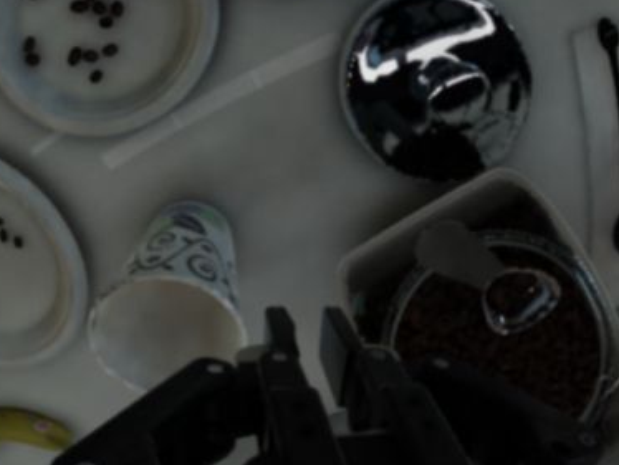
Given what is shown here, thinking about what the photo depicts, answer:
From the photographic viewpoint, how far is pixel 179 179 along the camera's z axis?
0.308 metres

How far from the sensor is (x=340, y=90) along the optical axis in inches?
11.31

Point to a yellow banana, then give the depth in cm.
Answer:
(10, 424), 38.5 cm

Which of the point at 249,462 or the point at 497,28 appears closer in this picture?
the point at 249,462

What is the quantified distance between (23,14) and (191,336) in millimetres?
244

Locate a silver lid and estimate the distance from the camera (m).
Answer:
(411, 71), 0.267 m

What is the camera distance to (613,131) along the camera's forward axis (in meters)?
0.311

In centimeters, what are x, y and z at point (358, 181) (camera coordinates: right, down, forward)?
(3.4, -3.6, 32.2)

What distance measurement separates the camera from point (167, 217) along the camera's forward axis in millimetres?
289

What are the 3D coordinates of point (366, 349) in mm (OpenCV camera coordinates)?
(17, 34, 132)

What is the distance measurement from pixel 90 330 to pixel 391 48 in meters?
0.235

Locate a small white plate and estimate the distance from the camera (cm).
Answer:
[174,35], 26.0 cm

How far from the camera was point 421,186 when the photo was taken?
12.88 inches

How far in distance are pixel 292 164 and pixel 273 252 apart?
2.77 inches

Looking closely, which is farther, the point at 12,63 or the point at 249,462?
the point at 12,63

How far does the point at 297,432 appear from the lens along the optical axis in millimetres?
85

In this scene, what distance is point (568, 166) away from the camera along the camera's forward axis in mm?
326

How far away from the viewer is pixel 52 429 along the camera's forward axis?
0.402 meters

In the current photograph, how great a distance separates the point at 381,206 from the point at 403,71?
4.00 inches

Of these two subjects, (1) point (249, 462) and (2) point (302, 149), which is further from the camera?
(2) point (302, 149)
